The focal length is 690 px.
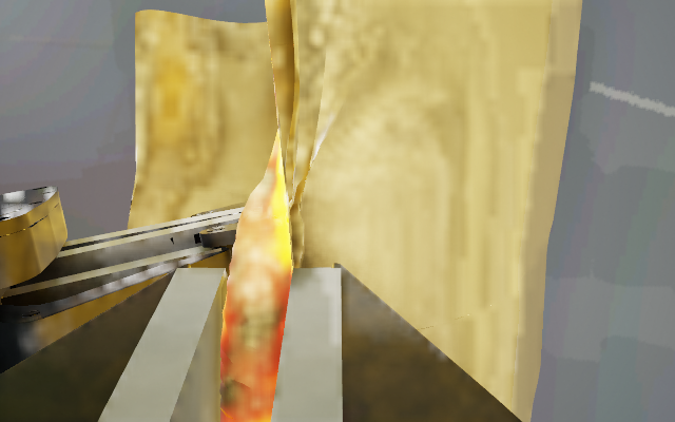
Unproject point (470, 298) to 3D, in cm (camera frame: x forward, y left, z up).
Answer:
(12.2, -2.4, -1.5)

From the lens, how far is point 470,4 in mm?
103

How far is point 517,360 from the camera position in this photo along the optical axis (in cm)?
14.4

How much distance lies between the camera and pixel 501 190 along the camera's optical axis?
124 millimetres

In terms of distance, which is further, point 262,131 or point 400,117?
point 262,131

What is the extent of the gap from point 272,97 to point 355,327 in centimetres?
14.8

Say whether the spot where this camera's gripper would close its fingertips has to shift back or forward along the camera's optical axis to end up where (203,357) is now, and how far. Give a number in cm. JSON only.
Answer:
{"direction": "back", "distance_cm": 1.8}

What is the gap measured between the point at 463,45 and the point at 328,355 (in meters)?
0.057

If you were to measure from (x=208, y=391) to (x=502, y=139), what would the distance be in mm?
70

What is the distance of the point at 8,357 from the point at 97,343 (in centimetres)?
7.5

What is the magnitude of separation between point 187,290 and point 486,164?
0.060 meters

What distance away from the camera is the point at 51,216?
0.523 ft

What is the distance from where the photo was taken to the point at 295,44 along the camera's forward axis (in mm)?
87

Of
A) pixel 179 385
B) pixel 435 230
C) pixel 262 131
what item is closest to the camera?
pixel 179 385

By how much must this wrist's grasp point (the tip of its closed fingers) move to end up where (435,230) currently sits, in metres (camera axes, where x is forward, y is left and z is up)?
(0.022, -0.026, 0.017)

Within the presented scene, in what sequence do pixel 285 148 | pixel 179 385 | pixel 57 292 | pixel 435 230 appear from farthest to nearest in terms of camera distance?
pixel 57 292 → pixel 435 230 → pixel 285 148 → pixel 179 385

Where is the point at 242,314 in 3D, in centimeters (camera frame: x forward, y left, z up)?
(8.0, 1.1, -1.2)

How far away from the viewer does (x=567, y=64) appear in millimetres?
163

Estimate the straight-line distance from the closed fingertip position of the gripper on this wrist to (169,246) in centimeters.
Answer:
8.5

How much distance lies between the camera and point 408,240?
10.8cm

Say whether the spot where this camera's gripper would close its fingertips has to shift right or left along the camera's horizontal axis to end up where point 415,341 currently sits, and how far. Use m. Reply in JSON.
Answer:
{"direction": "right", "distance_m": 0.018}

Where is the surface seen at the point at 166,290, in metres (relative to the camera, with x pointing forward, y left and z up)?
(0.080, 0.020, -0.009)

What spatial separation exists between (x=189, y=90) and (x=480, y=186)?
0.415 feet

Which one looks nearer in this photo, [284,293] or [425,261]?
[284,293]

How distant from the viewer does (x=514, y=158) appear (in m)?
0.126

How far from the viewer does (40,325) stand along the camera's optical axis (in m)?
0.128

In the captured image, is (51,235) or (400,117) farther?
(51,235)
